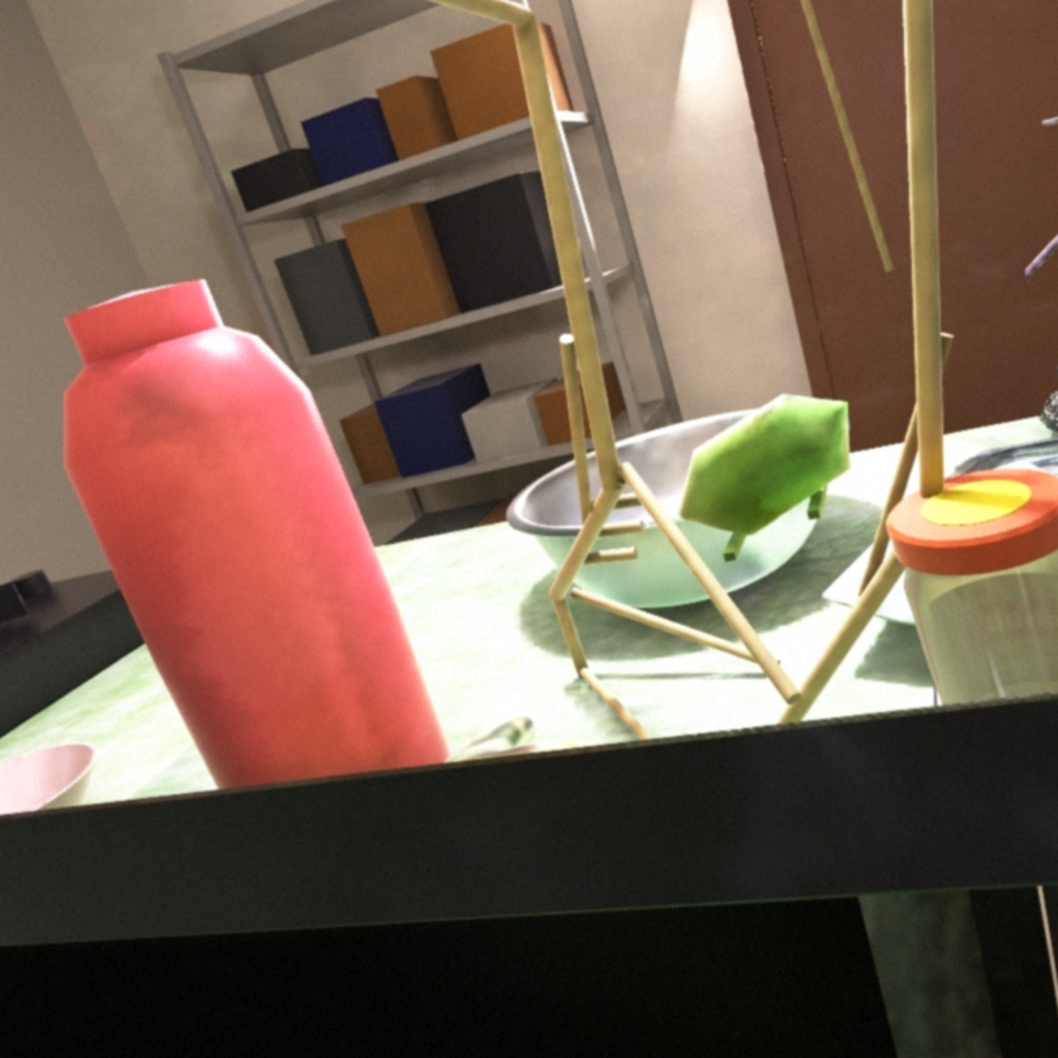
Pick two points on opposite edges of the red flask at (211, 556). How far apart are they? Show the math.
Actual span ≈ 11.7 cm
Edge pixels: (122, 594), (354, 498)
Apparent span = sqrt((354 - 122)^2 + (594 - 498)^2) = 251 px
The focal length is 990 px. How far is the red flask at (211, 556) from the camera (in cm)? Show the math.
Depth = focal length * actual span / apparent span = 990 * 11.7 / 251 = 46.1 cm
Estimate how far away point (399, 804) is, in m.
0.42
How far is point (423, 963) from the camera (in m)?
0.47
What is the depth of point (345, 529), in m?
0.49
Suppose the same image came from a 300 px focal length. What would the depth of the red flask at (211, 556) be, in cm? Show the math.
Depth = focal length * actual span / apparent span = 300 * 11.7 / 251 = 14.0 cm
